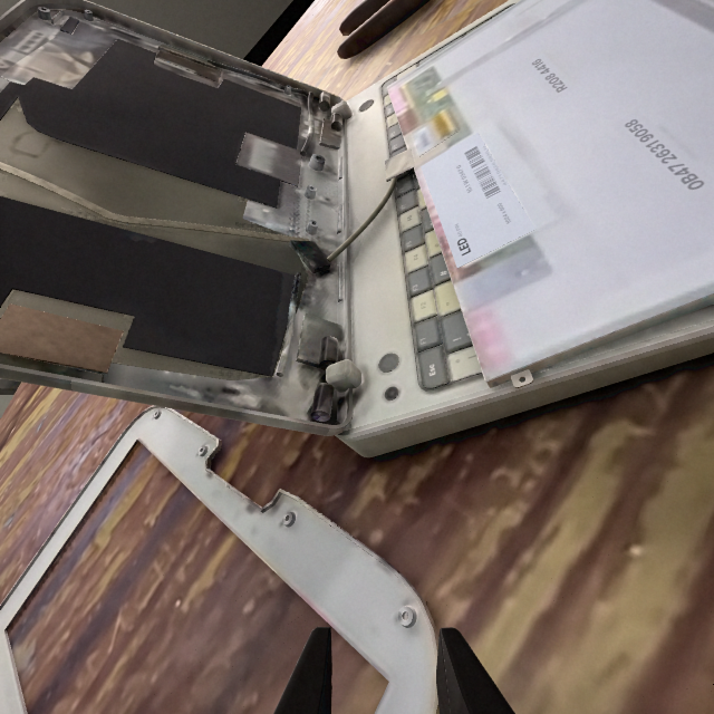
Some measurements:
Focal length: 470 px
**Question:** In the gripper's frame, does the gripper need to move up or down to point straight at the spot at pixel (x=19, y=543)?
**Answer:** down

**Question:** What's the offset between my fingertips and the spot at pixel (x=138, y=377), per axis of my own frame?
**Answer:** 79 mm left / 22 mm up / 82 mm forward

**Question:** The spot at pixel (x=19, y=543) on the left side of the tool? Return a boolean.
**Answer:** true

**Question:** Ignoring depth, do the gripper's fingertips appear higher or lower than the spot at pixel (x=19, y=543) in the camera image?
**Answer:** lower

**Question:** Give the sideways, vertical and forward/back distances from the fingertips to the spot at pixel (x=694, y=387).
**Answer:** 94 mm right / 27 mm up / 63 mm forward

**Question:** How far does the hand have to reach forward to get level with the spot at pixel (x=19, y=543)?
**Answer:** 192 mm

